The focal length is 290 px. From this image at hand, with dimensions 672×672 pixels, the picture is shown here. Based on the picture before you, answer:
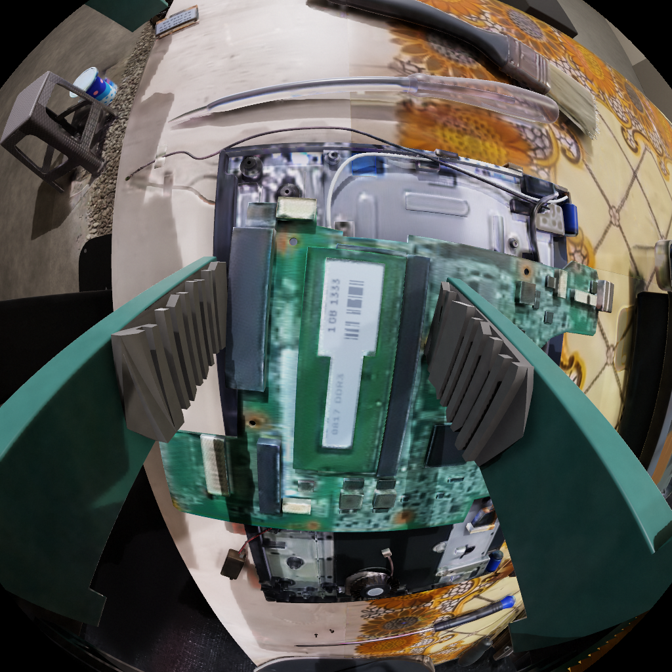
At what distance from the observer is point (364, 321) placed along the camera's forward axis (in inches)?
3.16

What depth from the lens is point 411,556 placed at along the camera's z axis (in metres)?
0.138

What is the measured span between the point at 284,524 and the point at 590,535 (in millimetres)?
106

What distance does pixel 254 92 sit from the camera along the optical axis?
3.71 inches

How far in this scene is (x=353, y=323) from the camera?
3.16 inches

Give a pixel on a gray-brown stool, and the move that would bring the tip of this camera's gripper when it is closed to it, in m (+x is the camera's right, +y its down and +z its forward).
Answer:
[92,163], offset (-1.079, -0.761, 0.703)

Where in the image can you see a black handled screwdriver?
(478,613)

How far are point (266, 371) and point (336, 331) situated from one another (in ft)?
0.080

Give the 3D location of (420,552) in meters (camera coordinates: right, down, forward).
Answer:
(0.053, 0.134, 0.137)

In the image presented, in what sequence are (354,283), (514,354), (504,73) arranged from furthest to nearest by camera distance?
(504,73), (354,283), (514,354)

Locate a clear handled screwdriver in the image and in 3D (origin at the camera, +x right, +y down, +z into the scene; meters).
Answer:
(493,98), at (0.077, -0.116, 0.091)

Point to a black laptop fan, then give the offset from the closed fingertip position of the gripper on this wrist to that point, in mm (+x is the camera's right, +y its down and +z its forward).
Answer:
(361, 585), offset (18, 165, 53)

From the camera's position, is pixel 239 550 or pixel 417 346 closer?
pixel 417 346

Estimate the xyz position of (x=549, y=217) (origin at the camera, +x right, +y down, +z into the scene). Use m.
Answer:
(0.103, -0.057, 0.103)

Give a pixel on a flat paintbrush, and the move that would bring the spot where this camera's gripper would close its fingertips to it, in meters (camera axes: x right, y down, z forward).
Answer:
[542, 84], offset (0.127, -0.143, 0.014)

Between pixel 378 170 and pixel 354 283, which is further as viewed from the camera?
pixel 378 170

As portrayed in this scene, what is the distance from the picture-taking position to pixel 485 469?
0.046 meters

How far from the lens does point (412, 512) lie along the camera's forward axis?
0.098 metres

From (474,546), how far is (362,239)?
0.657 ft

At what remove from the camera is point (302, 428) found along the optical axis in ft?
0.279

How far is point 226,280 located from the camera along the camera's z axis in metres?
0.074

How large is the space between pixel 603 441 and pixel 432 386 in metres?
0.067
